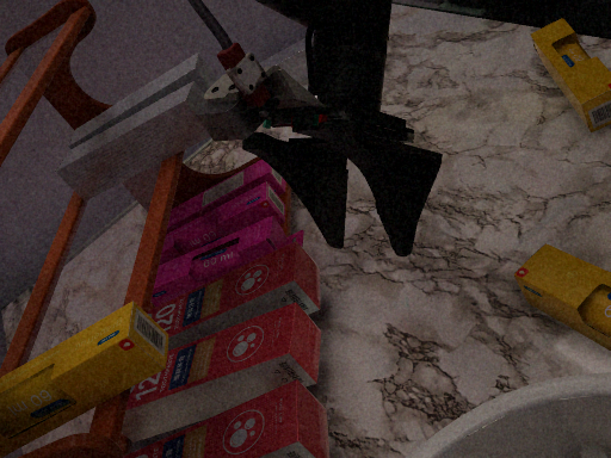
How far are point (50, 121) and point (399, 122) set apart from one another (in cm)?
66.3

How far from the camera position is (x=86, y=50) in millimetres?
1027

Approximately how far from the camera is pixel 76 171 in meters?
0.728

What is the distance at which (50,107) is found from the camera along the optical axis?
3.387 ft

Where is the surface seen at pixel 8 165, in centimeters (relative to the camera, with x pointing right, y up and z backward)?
(-42.2, 9.1, -103.5)

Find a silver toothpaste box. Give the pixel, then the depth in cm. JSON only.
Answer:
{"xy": [135, 142], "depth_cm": 69.9}

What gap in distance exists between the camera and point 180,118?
67.7cm

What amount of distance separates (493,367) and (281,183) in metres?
0.368

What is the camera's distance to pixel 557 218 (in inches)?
23.90

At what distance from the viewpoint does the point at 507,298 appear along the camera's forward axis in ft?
1.884

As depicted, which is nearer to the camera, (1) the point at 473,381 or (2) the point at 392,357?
(1) the point at 473,381

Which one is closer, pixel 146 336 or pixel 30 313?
pixel 146 336

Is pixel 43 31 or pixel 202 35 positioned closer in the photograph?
pixel 43 31

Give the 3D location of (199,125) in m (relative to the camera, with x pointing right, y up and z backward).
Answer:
(-0.099, 0.097, -0.680)

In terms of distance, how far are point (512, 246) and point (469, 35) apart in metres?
0.397

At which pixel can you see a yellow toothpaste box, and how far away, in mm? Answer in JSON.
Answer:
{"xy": [584, 82], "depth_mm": 661}

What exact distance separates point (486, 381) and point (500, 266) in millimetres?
112

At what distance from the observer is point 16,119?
1.858ft

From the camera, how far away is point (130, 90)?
1.072 metres
